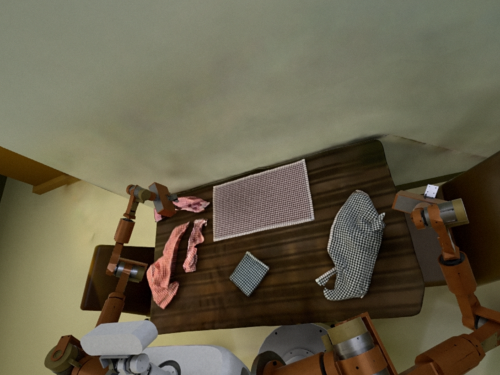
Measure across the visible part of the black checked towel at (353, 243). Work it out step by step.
Physical size ≈ 42.1 cm
Edges: (337, 300), (368, 196)
Apparent size = √((368 - 337)² + (300 - 196)²) = 109 px
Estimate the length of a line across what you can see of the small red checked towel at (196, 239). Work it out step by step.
Physical size ≈ 28.2 cm
Edges: (188, 272), (202, 217)
Apparent size = √((202 - 188)² + (272 - 217)²) = 57 px
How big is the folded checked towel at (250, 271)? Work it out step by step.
Physical size ≈ 16.3 cm
Edges: (238, 288), (259, 259)
Apparent size = √((259 - 238)² + (288 - 259)²) = 36 px
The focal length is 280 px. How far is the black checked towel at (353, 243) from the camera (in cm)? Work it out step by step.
Depth = focal length · physical size / apparent size = 280 · 42.1 / 109 = 108.1 cm
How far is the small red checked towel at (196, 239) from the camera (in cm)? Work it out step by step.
Depth = focal length · physical size / apparent size = 280 · 28.2 / 57 = 138.5 cm
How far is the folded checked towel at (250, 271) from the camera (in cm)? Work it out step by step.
Depth = focal length · physical size / apparent size = 280 · 16.3 / 36 = 126.8 cm
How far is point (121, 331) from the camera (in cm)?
50.7
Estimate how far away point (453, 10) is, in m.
0.72
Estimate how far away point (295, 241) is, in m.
1.20
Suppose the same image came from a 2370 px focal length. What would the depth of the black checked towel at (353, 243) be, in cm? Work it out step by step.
Depth = focal length · physical size / apparent size = 2370 · 42.1 / 109 = 915.4 cm
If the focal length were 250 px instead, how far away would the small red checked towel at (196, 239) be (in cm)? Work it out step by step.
Depth = focal length · physical size / apparent size = 250 · 28.2 / 57 = 123.7 cm
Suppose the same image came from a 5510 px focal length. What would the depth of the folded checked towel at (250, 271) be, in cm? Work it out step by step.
Depth = focal length · physical size / apparent size = 5510 · 16.3 / 36 = 2494.8 cm
